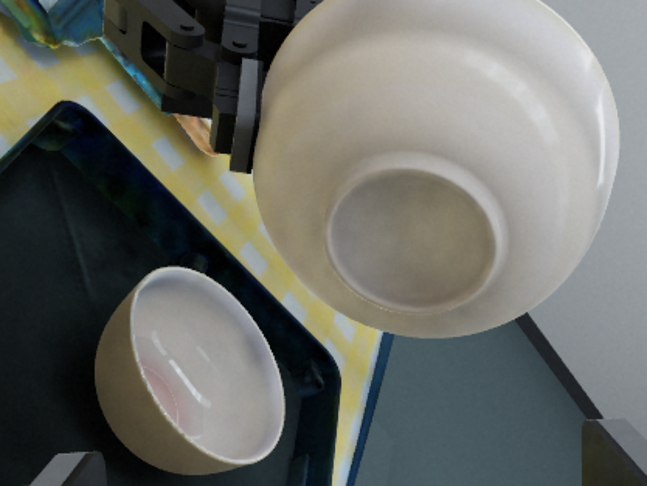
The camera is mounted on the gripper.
[request] Depth estimate for pixel [309, 135], please. A rough figure will do.
[reply] 21 cm.
[request] Distance of the bowl at [466, 171] relative to pixel [272, 163]? A rough figure will do.
[reply] 6 cm.
[request] Is pixel [33, 92] nearer the camera than the bowl at [466, 171] is? Yes or no?
[reply] No.
[request] What distance separates pixel [236, 89] from the camera? A rough figure will do.
[reply] 24 cm.
[request] distance from camera to pixel [272, 163]? A rough figure will do.
[reply] 22 cm.
[request] What distance is pixel [47, 73] from the camera at? A rough figure will do.
[reply] 56 cm.
[request] Estimate how far from the lens pixel [154, 162] is. A rough figure will do.
[reply] 61 cm.
[request] I want to know how far pixel [204, 440] is from the camera. A rough figure will do.
[reply] 47 cm.
